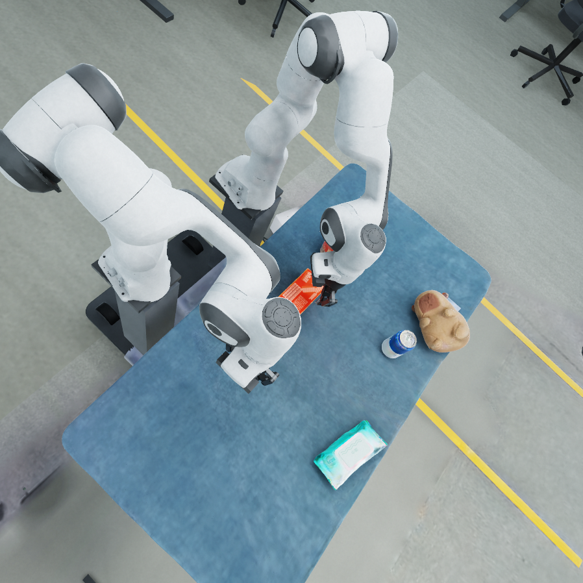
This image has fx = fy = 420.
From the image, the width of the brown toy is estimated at 13 cm.
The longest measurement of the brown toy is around 21 cm.
